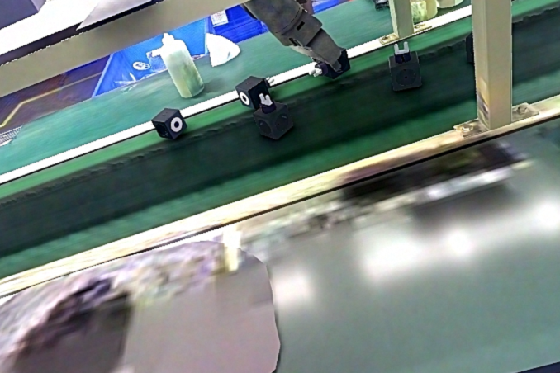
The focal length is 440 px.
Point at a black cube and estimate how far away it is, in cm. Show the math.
Pixel: (401, 63)
Opposite edges: (401, 49), (408, 88)
Size in pixels = sqrt((408 - 401)**2 + (88 - 49)**2) = 40 px
Physical size ~ 8.2 cm
Distance = focal length * physical size / size in pixels = 440 * 8.2 / 40 = 90.2 cm
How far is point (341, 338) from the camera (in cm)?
55.9
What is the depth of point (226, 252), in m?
0.736
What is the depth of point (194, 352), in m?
0.607
